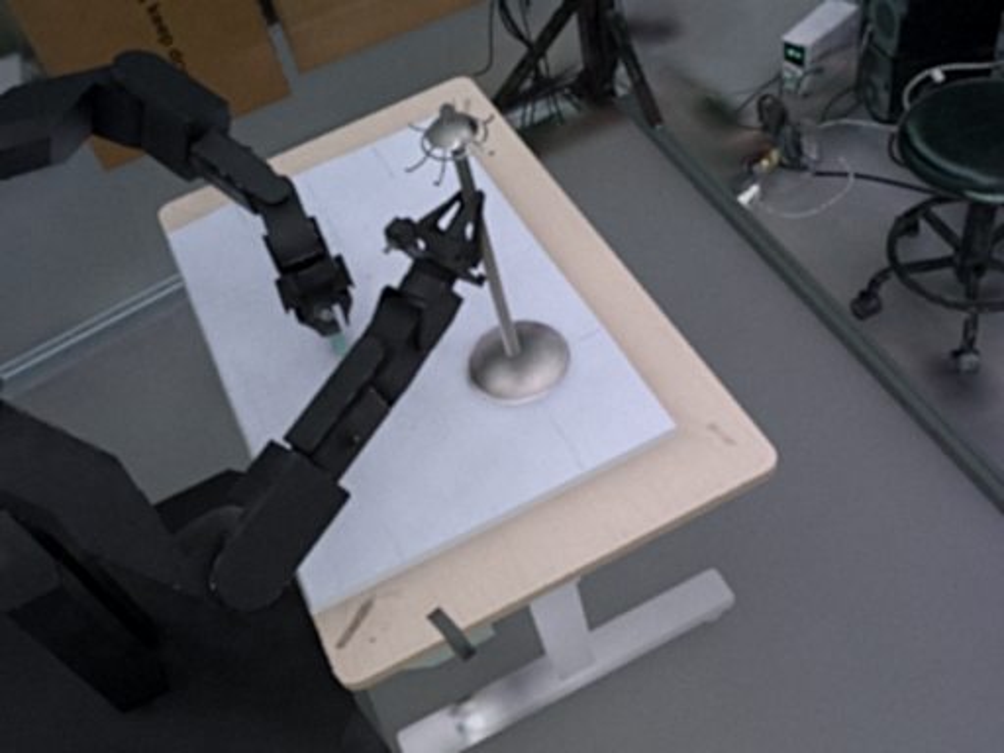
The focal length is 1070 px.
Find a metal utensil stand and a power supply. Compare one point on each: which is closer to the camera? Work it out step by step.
Metal utensil stand: at (512, 367), depth ≈ 144.5 cm
Power supply: at (806, 53), depth ≈ 259.3 cm
Compare the depths: 144.5 < 259.3
Closer to the camera: metal utensil stand
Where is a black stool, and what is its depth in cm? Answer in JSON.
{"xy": [965, 159], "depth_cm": 184.1}
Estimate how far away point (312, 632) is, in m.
1.726
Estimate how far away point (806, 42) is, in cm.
258.9
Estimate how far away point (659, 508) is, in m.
1.314
